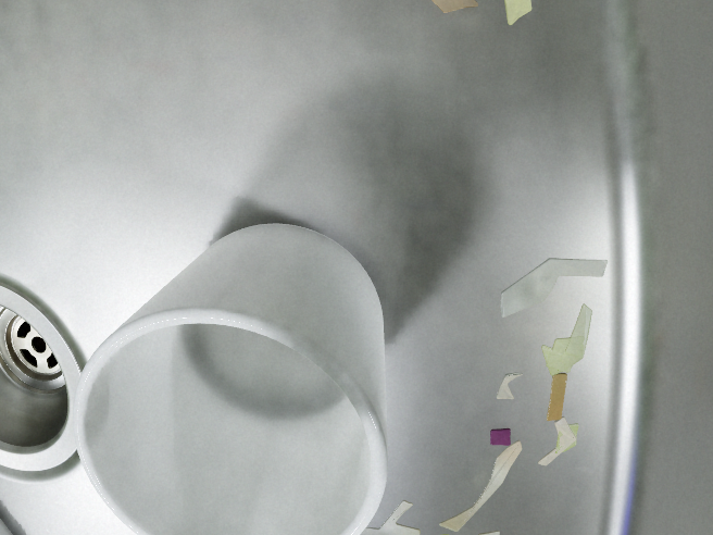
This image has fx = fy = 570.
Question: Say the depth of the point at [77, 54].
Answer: Roughly 200 mm.

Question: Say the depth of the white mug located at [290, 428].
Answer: Roughly 219 mm.

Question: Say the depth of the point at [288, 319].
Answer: Roughly 129 mm.

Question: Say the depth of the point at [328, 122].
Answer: Roughly 209 mm.

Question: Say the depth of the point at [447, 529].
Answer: Roughly 260 mm.

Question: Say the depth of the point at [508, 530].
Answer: Roughly 261 mm.

